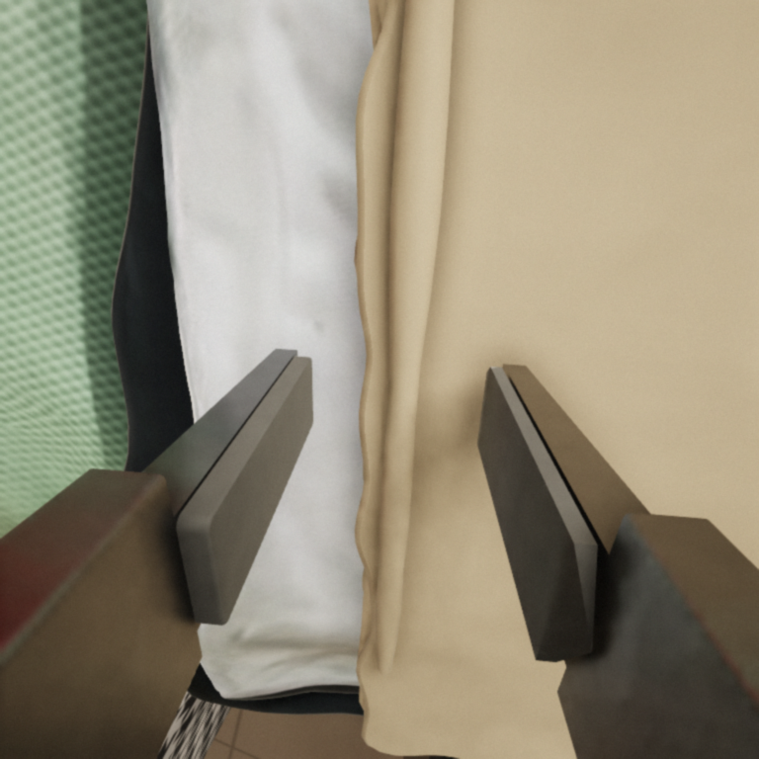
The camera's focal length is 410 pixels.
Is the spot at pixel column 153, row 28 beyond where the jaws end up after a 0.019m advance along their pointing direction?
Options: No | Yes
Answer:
Yes
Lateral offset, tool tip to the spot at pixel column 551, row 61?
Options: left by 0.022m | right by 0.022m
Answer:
right by 0.022m
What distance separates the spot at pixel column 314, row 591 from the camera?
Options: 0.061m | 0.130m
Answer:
0.130m
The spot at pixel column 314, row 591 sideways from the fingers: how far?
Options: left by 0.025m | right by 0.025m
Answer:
left by 0.025m
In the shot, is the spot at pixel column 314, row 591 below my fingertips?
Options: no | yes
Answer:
yes
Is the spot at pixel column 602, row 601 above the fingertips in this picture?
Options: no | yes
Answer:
no
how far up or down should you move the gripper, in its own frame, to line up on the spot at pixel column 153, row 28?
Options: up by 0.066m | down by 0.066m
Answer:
up by 0.066m
